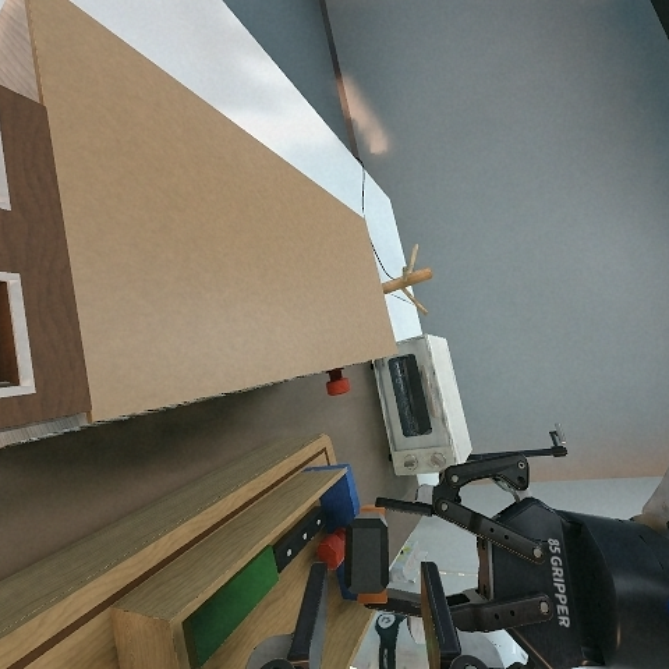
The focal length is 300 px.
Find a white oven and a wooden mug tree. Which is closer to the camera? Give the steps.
White oven: pixel (432, 424), depth ≈ 79.2 cm
Wooden mug tree: pixel (390, 285), depth ≈ 61.6 cm
Compare the depths: 61.6 < 79.2
Answer: wooden mug tree
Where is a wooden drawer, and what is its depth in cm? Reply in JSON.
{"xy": [64, 567], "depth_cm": 23.1}
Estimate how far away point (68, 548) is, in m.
0.268
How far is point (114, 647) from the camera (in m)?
0.202
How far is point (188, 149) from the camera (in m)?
0.206
